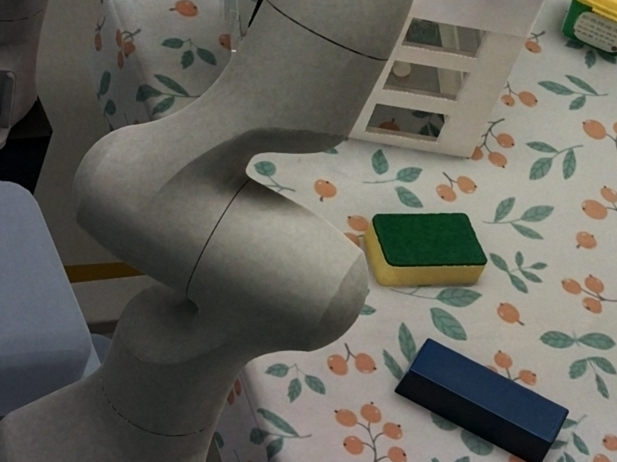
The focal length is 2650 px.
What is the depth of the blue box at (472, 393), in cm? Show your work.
Real span: about 15.7 cm
Edges: (411, 361), (556, 437)
Span in the image = sqrt((556 - 411)^2 + (437 - 361)^2) = 164 px
Distance from the camera = focal length * real span / span in the image = 2650 * 15.7 / 164 = 253.7 cm
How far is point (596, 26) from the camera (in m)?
2.97
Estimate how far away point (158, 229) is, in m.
2.11
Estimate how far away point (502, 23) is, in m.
2.67
